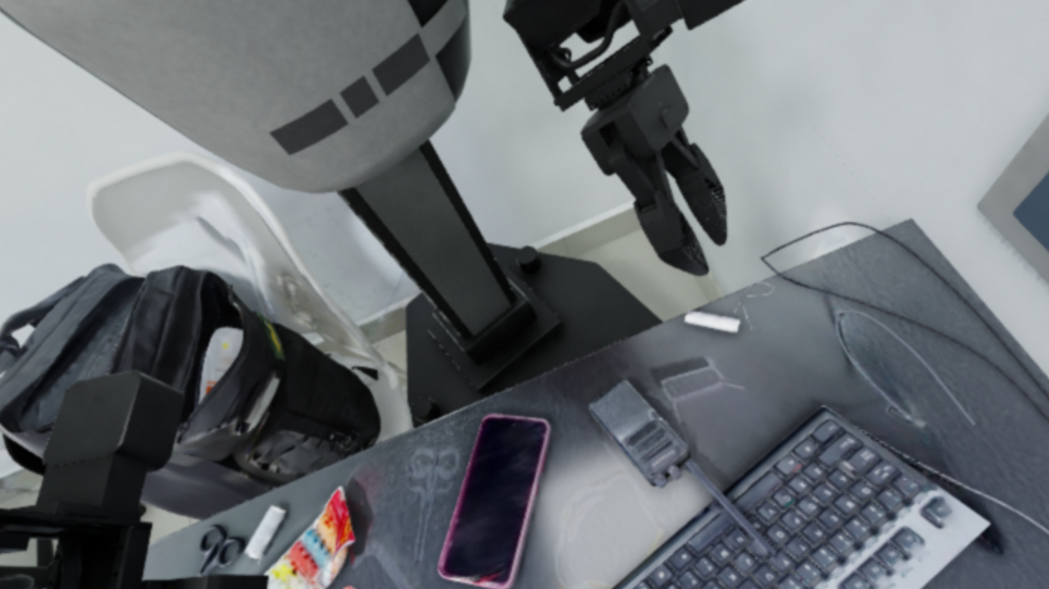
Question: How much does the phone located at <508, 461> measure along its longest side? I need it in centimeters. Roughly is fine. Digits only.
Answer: 18

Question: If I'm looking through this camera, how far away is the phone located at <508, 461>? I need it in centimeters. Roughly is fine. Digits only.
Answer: 56

